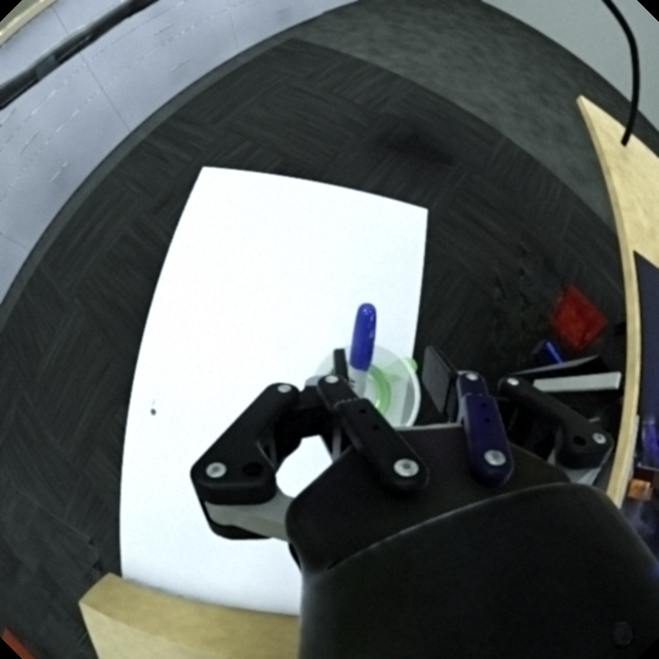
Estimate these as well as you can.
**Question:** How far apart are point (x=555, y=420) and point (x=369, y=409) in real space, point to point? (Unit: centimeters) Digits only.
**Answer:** 7.2

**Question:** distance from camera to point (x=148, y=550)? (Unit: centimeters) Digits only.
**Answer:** 26.3

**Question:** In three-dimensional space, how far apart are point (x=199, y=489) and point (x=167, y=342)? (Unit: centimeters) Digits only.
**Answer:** 28.5

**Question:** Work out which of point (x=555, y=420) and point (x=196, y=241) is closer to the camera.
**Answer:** point (x=555, y=420)

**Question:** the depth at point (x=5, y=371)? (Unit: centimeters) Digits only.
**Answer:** 91.5

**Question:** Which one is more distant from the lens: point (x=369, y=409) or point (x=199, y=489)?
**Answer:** point (x=369, y=409)

